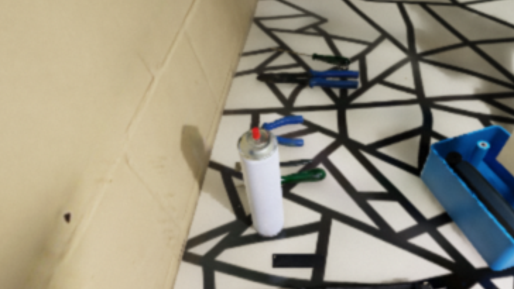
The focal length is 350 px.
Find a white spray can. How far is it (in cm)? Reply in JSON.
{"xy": [254, 154], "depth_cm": 44.2}
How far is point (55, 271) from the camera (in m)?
0.36
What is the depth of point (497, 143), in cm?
59.5
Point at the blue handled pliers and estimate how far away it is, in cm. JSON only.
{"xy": [325, 79], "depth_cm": 82.6}
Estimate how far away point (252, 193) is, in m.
0.51
